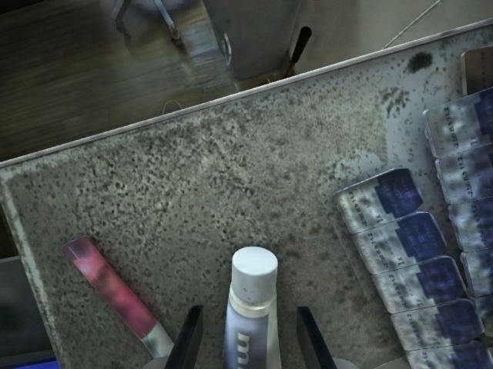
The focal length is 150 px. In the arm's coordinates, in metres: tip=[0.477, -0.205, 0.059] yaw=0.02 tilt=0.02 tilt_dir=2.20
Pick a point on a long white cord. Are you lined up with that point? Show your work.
Long white cord: pixel (430, 10)
Going straight down, the gripper lands at: (249, 301)
Offset right in the picture: about 0.257 m
Offset up in the picture: about 0.326 m
Picture right, in the arm's axes = (cos(yaw), sin(yaw)) = (cos(0.02), sin(0.02)) = (1.000, 0.020)
Picture up, in the arm's axes = (-sin(yaw), cos(yaw)) = (-0.020, 1.000)
Move = offset right * picture right + offset up * picture up = 0.257 * (1.000, 0.020) + 0.326 * (-0.020, 1.000) = (0.250, 0.331) m
Target = tip + move = (0.477, -0.205) + (0.250, 0.331) = (0.727, 0.126) m
Distance to move = sqrt(0.250^2 + 0.331^2) = 0.415 m
Lined up (within 0.02 m)? 0.415 >= 0.02, so no
